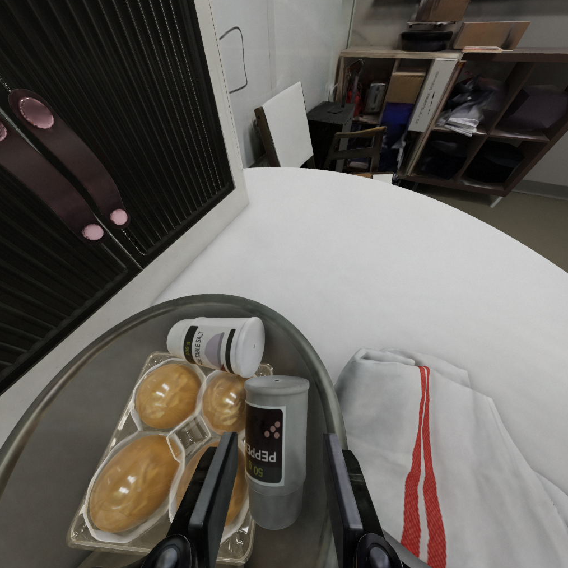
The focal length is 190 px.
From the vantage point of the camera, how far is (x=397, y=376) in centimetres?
14.0

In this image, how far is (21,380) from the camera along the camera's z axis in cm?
16.4

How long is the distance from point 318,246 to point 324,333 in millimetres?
148

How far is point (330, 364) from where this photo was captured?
210mm

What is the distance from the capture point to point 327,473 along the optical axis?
83 millimetres

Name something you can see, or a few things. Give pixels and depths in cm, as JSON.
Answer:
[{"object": "white container", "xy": [219, 352], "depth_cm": 13.3}, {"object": "pepper shaker", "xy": [281, 496], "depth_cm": 10.3}]

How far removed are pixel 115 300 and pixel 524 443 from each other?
1.365ft

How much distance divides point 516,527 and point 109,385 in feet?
0.983

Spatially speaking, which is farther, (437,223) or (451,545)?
(437,223)

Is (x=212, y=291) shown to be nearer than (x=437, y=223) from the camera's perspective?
Yes

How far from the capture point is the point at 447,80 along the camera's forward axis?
115.4 centimetres

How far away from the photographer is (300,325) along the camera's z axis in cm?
23.7

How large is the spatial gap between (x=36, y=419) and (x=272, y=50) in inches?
45.46

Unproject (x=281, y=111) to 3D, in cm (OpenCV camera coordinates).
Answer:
(-1.1, -75.3, 85.9)

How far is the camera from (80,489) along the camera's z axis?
0.130m

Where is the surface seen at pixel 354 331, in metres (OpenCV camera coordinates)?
(0.085, 0.058, 0.231)

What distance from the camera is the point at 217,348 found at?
5.25 inches
